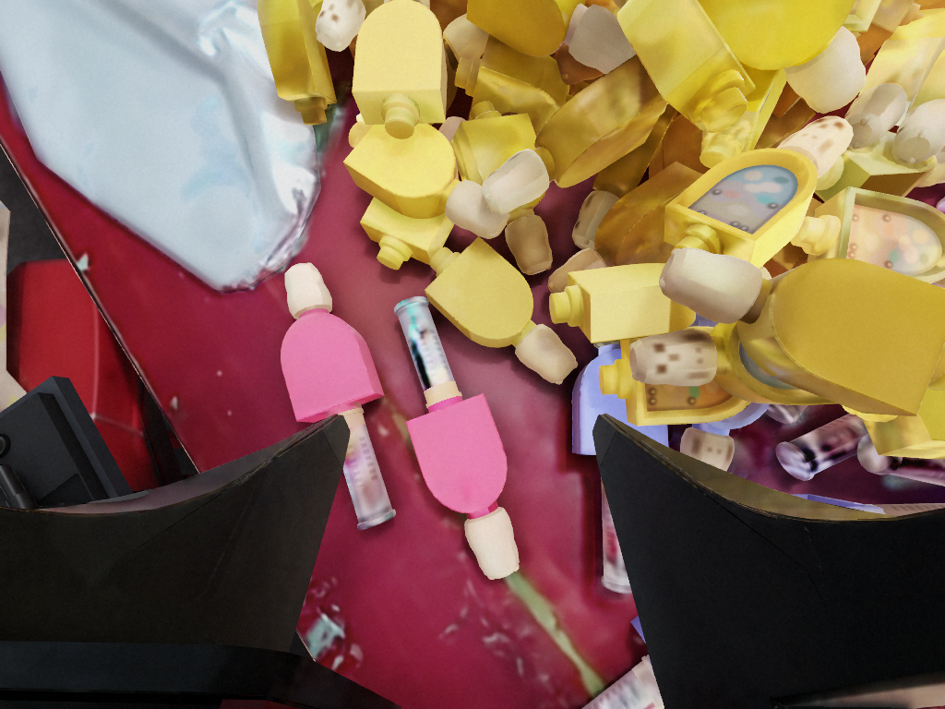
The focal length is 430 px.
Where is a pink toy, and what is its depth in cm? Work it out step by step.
Location: (320, 373)
Endpoints: (293, 266), (379, 524)
Apparent span = √((379 − 293)² + (524 − 266)²) = 272 px
Physical span ≈ 17.0 cm
Depth = focal length × physical span ÷ apparent span = 430 × 17.0 ÷ 272 = 26.9 cm
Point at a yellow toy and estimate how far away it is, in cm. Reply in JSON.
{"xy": [711, 74], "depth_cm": 17.6}
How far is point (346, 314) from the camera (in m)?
0.29
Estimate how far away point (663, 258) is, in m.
0.26
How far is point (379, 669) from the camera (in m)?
0.25
